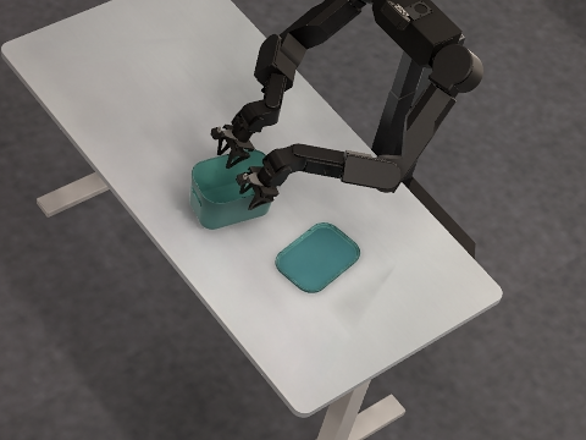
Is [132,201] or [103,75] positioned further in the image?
[103,75]

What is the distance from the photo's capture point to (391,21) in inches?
168.17

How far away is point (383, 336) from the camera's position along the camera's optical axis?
4366 millimetres

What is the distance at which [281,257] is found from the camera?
4479 mm

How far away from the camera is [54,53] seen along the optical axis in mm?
4835

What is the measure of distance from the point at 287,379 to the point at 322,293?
1.063 feet

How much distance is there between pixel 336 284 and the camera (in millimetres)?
4454

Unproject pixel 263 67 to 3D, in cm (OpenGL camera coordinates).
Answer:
(-9.0, 45.6, -450.7)

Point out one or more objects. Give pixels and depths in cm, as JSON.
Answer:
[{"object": "teal plastic lid", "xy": [310, 271], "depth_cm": 446.3}]

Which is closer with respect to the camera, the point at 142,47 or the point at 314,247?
the point at 314,247

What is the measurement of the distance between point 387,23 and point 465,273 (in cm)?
79.1

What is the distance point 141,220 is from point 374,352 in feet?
2.62

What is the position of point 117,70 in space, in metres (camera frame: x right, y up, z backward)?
(-0.565, 0.482, -4.835)

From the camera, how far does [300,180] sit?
4.68 m

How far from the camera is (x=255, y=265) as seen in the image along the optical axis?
4446 mm

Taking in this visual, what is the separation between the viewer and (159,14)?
5022 millimetres

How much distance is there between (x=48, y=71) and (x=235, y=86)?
1.973ft
